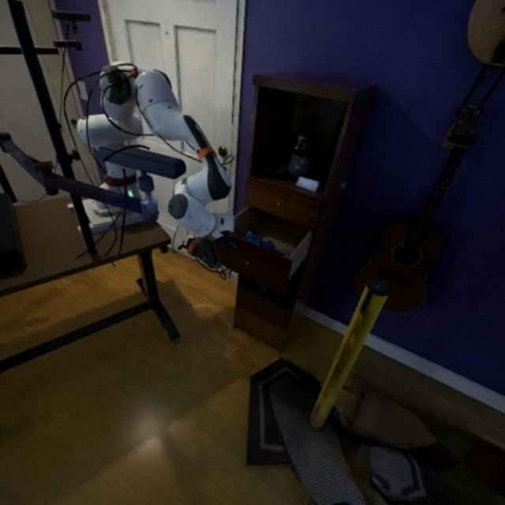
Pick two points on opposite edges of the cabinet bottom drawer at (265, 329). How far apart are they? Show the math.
Actual size: about 34.7 cm
Endpoints: (235, 314), (284, 339)
Apparent size = sqrt((284 - 235)^2 + (339 - 314)^2) = 55 px
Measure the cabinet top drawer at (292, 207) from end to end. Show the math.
Actual size: about 35.3 cm
Endpoints: (245, 191), (319, 216)
Apparent size = sqrt((319 - 245)^2 + (216 - 191)^2) = 78 px
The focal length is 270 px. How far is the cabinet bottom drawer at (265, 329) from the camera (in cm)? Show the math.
Distance = focal length * actual size / apparent size = 270 * 34.7 / 55 = 170.3 cm
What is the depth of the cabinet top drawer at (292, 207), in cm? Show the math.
Distance = focal length * actual size / apparent size = 270 * 35.3 / 78 = 122.2 cm
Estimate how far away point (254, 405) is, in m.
1.474
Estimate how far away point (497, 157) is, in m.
1.078
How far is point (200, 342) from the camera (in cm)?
177.9
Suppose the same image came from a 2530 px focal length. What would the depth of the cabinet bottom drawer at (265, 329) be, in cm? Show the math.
Distance = focal length * actual size / apparent size = 2530 * 34.7 / 55 = 1596.2 cm
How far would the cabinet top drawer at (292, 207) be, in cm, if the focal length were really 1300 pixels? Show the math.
Distance = focal length * actual size / apparent size = 1300 * 35.3 / 78 = 588.3 cm
